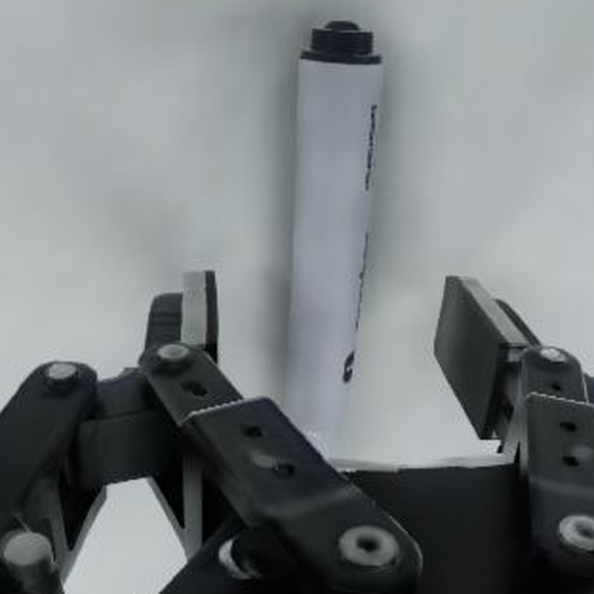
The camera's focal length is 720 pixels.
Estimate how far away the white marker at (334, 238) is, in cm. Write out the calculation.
Actual size ≈ 1.6 cm
Edges: (293, 237), (367, 240)
Apparent size = √((367 − 293)² + (240 − 237)²) = 74 px
Distance = focal length × actual size / apparent size = 720 × 1.6 / 74 = 15.6 cm
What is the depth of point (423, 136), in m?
0.157
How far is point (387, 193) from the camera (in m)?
0.164
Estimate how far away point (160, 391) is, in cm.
11.0
